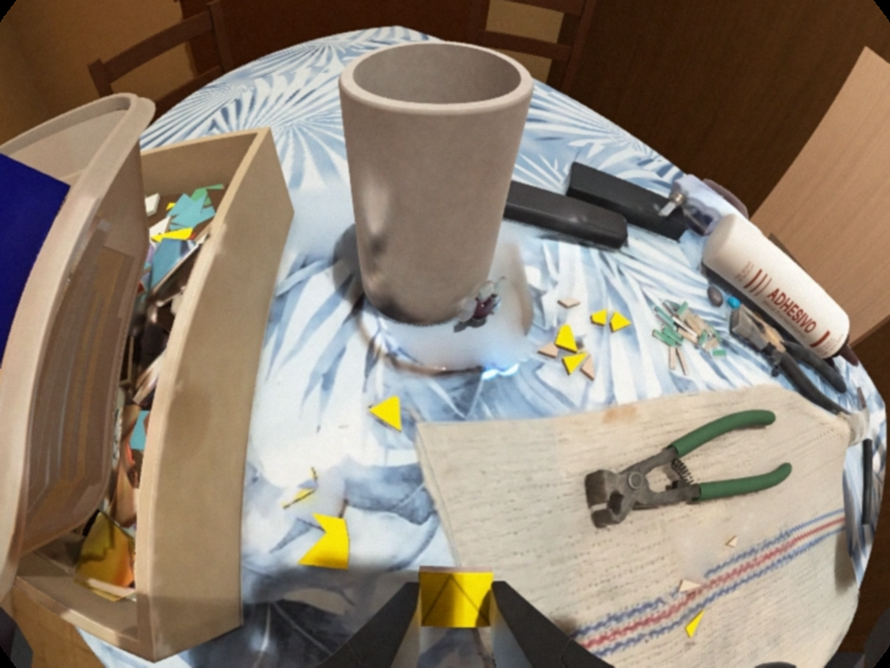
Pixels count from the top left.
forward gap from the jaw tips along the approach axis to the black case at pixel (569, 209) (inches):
7.9
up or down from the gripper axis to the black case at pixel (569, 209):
up
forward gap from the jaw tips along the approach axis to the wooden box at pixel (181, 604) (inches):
0.4
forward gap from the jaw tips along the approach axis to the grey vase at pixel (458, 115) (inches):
1.2
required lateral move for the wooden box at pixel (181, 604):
left
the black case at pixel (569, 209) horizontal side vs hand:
right
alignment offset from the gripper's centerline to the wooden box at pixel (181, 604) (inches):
4.3 left, then 1.5 down
